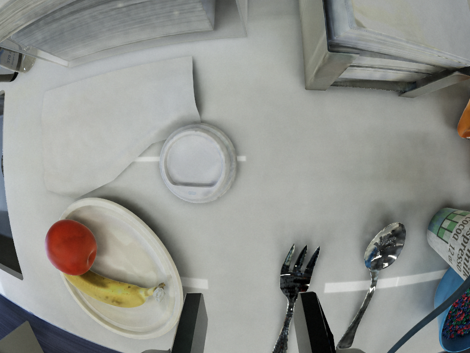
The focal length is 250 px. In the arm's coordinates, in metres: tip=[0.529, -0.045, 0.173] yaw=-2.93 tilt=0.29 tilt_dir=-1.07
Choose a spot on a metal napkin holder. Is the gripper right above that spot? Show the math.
Metal napkin holder: at (317, 57)
Where the gripper would land: (265, 204)
Error right in the picture ≈ 0.044 m
Error up in the picture ≈ 0.140 m
Picture right, in the arm's axes = (cos(yaw), sin(yaw)) = (cos(-2.93), sin(-2.93)) = (-0.978, -0.210)
Picture up, in the arm's axes = (-sin(yaw), cos(yaw)) = (0.210, -0.978)
Move = error right * picture right + error up * picture up = 0.044 * (-0.978, -0.210) + 0.140 * (0.210, -0.978) = (-0.014, -0.146) m
Target = tip + move = (0.529, -0.045) + (-0.014, -0.146) = (0.515, -0.191) m
Distance to move = sqrt((-0.014)^2 + (-0.146)^2) = 0.147 m
Lined up (within 0.02 m)? 0.147 >= 0.02, so no
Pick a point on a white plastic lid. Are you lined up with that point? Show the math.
White plastic lid: at (185, 173)
Where the gripper would land: (265, 204)
Error right in the picture ≈ -0.087 m
Error up in the picture ≈ 0.036 m
Picture right, in the arm's axes = (cos(yaw), sin(yaw)) = (cos(-2.93), sin(-2.93)) = (-0.978, -0.210)
Picture up, in the arm's axes = (-sin(yaw), cos(yaw)) = (0.210, -0.978)
Move = error right * picture right + error up * picture up = -0.087 * (-0.978, -0.210) + 0.036 * (0.210, -0.978) = (0.093, -0.017) m
Target = tip + move = (0.529, -0.045) + (0.093, -0.017) = (0.622, -0.062) m
Distance to move = sqrt(0.093^2 + (-0.017)^2) = 0.095 m
Lined up (within 0.02 m)? 0.095 >= 0.02, so no
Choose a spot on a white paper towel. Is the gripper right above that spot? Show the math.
White paper towel: at (146, 97)
Where the gripper would land: (265, 204)
Error right in the picture ≈ -0.145 m
Error up in the picture ≈ 0.126 m
Picture right, in the arm's axes = (cos(yaw), sin(yaw)) = (cos(-2.93), sin(-2.93)) = (-0.978, -0.210)
Picture up, in the arm's axes = (-sin(yaw), cos(yaw)) = (0.210, -0.978)
Move = error right * picture right + error up * picture up = -0.145 * (-0.978, -0.210) + 0.126 * (0.210, -0.978) = (0.168, -0.093) m
Target = tip + move = (0.529, -0.045) + (0.168, -0.093) = (0.697, -0.138) m
Distance to move = sqrt(0.168^2 + (-0.093)^2) = 0.192 m
Lined up (within 0.02 m)? 0.192 >= 0.02, so no
